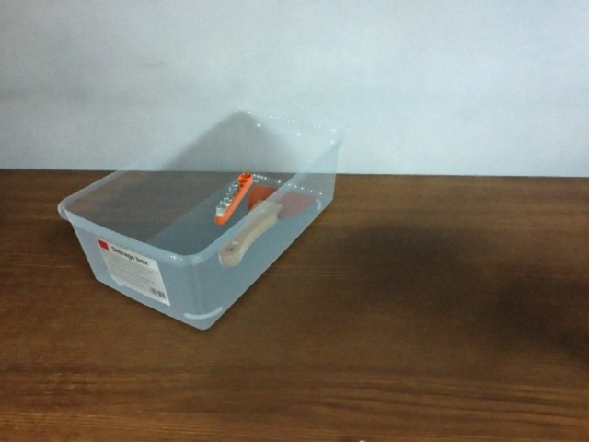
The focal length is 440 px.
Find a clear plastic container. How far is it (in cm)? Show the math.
Pixel: (167, 246)
Edges: (102, 281), (337, 155)
Span in pixels = √((337 − 102)² + (281 − 155)²) = 267 px
Physical span ≈ 31.4 cm
Distance = focal length × physical span / span in pixels = 440 × 31.4 / 267 = 51.7 cm
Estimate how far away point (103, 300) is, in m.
0.47
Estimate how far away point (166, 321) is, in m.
0.45
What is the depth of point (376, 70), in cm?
61.3
